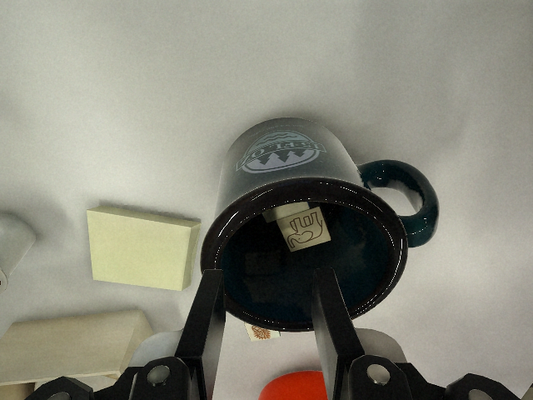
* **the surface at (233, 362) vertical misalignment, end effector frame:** 244mm down
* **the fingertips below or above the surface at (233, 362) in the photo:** Above
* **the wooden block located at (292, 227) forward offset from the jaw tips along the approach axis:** 83mm
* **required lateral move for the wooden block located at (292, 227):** Right
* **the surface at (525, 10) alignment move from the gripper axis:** 148mm to the right and 111mm up
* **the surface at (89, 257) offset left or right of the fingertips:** 155mm to the left
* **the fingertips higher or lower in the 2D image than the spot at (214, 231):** Lower
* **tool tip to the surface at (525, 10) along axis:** 108mm
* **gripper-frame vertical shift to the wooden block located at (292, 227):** 15mm down
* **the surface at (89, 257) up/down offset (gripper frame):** 69mm down
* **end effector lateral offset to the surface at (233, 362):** 41mm to the left
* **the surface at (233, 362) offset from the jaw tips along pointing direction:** 176mm
